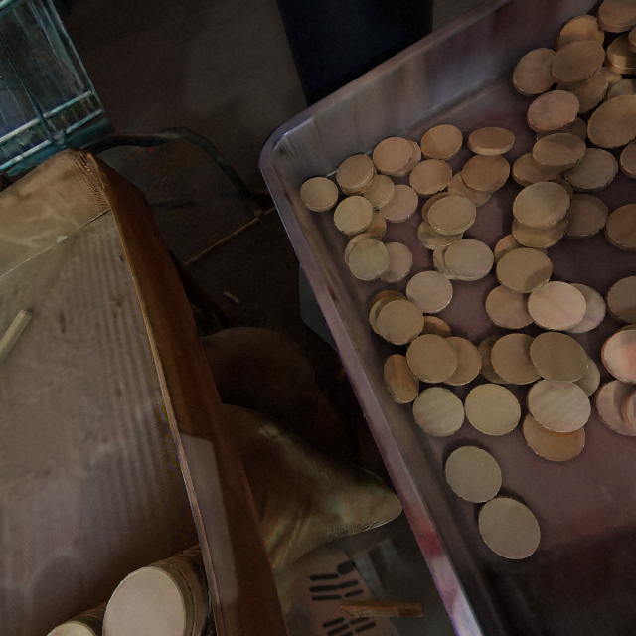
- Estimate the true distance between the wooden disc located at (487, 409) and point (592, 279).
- about 11.9 cm
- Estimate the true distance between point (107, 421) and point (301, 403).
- about 35.8 cm
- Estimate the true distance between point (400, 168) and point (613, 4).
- about 19.4 cm
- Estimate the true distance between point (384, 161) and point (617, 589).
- about 33.4 cm
